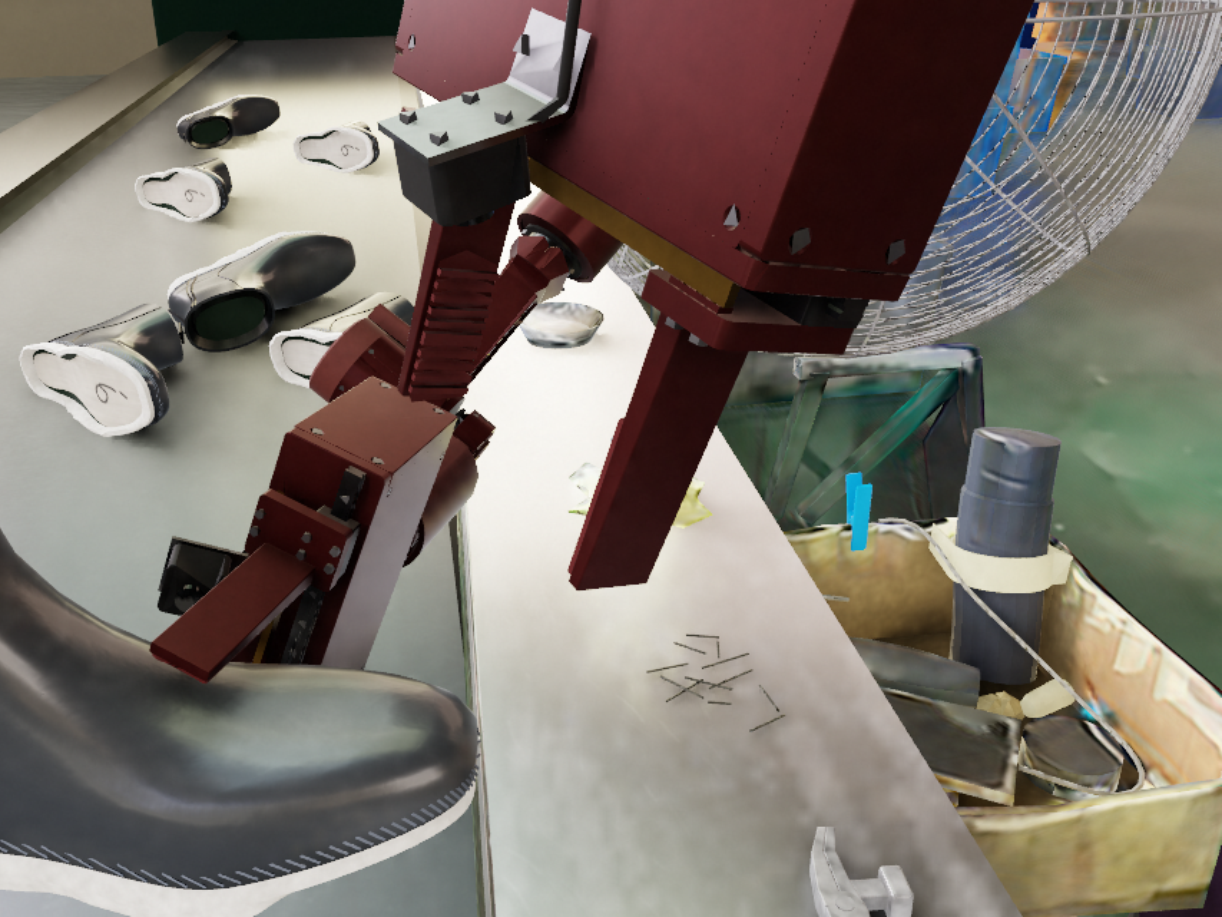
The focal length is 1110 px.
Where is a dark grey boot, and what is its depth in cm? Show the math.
Position in the image: (75, 366)
Endpoints: (51, 399), (183, 351)
Span in the image = sqrt((183 - 51)**2 + (399 - 351)**2) = 140 px
True span ~ 14.0 cm
Depth = focal length * true span / span in the image = 1110 * 14.0 / 140 = 111.0 cm
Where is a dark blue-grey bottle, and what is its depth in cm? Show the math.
Position in the image: (997, 522)
Endpoints: (1001, 557), (1006, 497)
Span in the image = sqrt((1006 - 1001)**2 + (557 - 497)**2) = 60 px
True span ~ 4.5 cm
Depth = focal length * true span / span in the image = 1110 * 4.5 / 60 = 83.2 cm
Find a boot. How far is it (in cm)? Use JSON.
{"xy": [298, 261], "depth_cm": 135.8}
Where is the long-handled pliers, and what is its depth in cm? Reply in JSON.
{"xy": [844, 903], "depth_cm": 47.1}
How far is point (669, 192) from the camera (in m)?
0.220
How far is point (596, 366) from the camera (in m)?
1.086
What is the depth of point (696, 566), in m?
0.747
